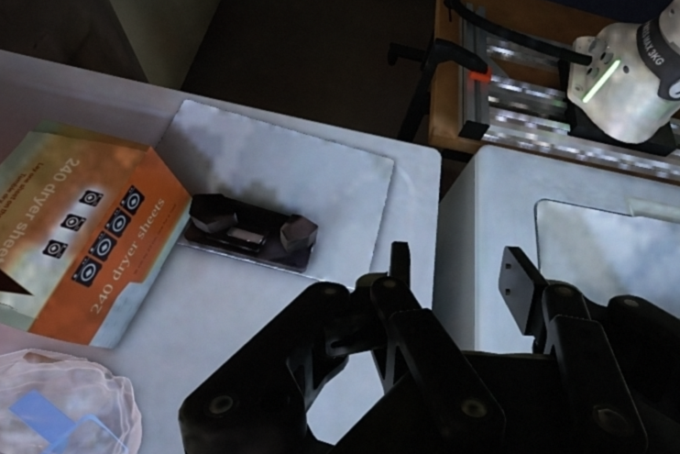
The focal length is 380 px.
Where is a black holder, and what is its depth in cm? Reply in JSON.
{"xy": [242, 240], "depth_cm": 43.1}
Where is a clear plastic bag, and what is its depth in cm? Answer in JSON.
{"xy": [65, 445], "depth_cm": 27.9}
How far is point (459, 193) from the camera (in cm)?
65.3
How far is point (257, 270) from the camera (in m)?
0.45
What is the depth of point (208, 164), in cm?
48.3
